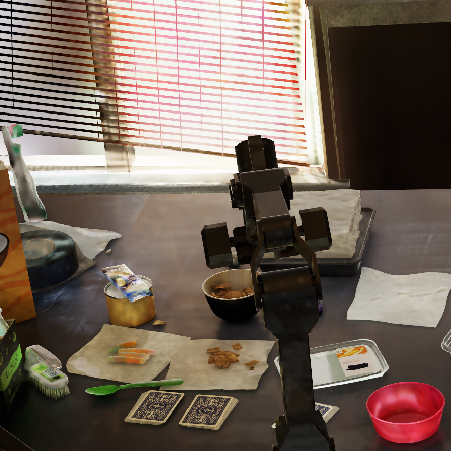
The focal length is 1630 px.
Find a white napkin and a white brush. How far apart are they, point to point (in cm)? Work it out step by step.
White napkin: at (403, 298), depth ≈ 284.6 cm
White brush: at (57, 384), depth ≈ 263.7 cm
Offset in the image plane ≈ 58.8 cm
Depth offset = 284.6 − 263.7 = 20.9 cm
Distance = √(offset in the image plane² + depth offset²) = √(58.8² + 20.9²) = 62.4 cm
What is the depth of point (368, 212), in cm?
310.8
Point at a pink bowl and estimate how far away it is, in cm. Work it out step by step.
Location: (410, 410)
Edges: (368, 412), (442, 412)
Size in the image = 442 − 368 = 74 px
True size ≈ 11.8 cm
Distance = focal length × true size / size in the image = 1630 × 11.8 / 74 = 259.9 cm
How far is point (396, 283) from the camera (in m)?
2.896
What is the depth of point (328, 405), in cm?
256.3
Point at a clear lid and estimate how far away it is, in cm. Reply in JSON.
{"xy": [350, 355], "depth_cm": 268.4}
